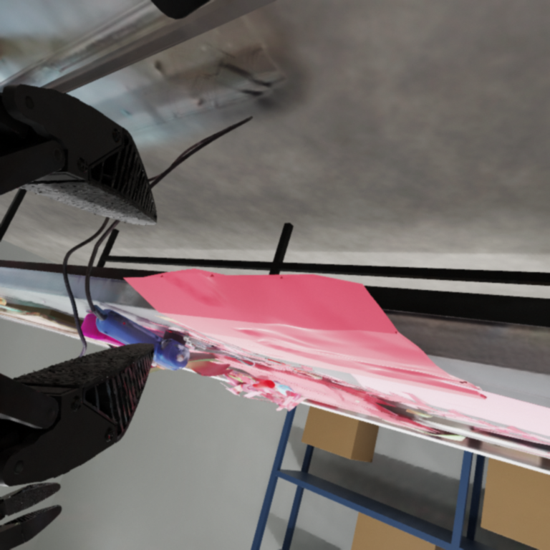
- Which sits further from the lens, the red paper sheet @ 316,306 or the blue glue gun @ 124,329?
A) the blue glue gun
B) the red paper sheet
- A
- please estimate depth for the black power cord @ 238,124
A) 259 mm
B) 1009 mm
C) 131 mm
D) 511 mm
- D
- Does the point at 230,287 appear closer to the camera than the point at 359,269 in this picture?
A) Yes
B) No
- A
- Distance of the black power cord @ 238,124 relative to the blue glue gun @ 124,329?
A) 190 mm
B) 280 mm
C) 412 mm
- B
